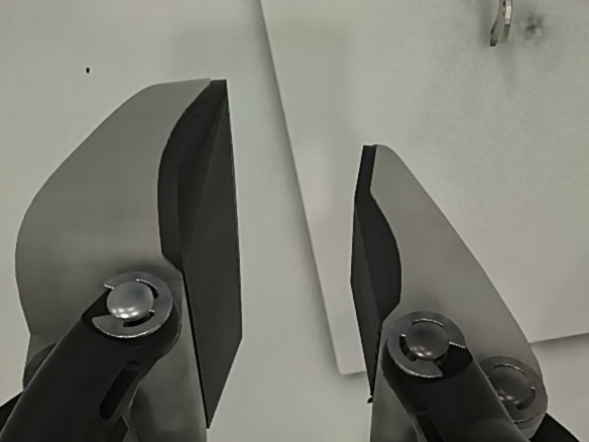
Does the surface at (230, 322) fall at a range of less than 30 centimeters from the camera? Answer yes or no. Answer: yes
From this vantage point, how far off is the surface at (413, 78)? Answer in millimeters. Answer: approx. 267 millimeters
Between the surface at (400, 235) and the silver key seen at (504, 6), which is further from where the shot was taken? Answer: the silver key seen at (504, 6)
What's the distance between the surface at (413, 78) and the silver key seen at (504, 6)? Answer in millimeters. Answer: approx. 45 millimeters
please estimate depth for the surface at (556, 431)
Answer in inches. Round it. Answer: approx. 4 inches
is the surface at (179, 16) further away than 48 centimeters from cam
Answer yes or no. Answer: no
